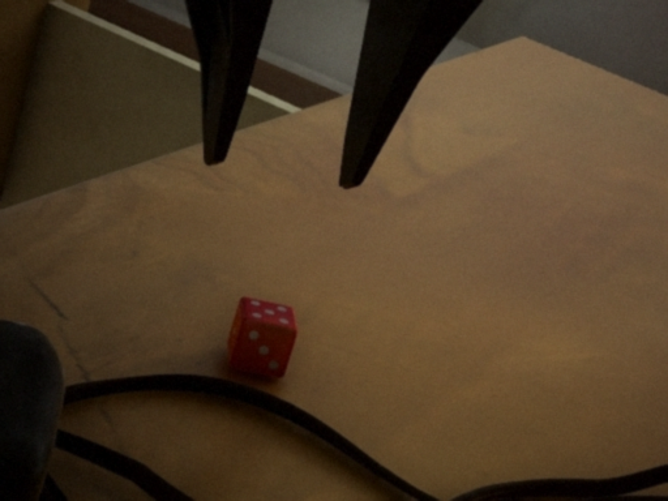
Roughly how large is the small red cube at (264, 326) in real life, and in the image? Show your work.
True size ≈ 2.0 cm
Opposite edges: (254, 372), (270, 302)
Apparent size = √((270 - 254)² + (372 - 302)²) = 72 px
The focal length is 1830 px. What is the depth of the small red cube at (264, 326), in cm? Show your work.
Depth = focal length × true size / apparent size = 1830 × 2.0 / 72 = 50.8 cm
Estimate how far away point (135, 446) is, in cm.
44.2
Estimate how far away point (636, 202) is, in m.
0.72
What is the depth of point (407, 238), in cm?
62.0
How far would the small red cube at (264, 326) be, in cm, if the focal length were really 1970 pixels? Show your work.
Depth = focal length × true size / apparent size = 1970 × 2.0 / 72 = 54.7 cm
